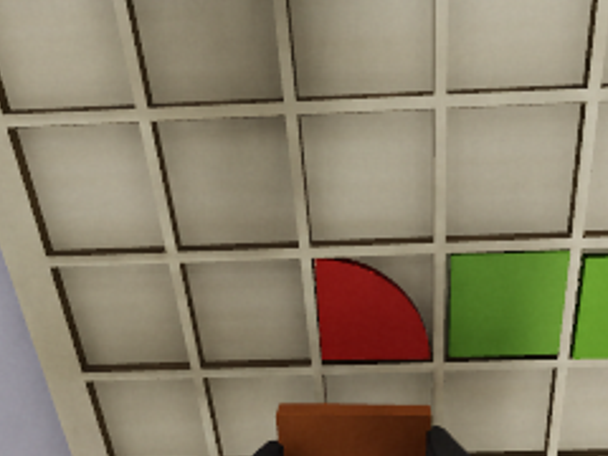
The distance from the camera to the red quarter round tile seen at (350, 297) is 124 mm.
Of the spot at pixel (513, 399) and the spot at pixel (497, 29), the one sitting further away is the spot at pixel (513, 399).
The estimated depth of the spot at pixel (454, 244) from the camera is 118 mm.
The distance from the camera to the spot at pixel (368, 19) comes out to 110 mm.
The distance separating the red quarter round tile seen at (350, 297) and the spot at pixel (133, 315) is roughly 50 mm.
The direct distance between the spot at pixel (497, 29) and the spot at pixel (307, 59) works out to 35 mm.
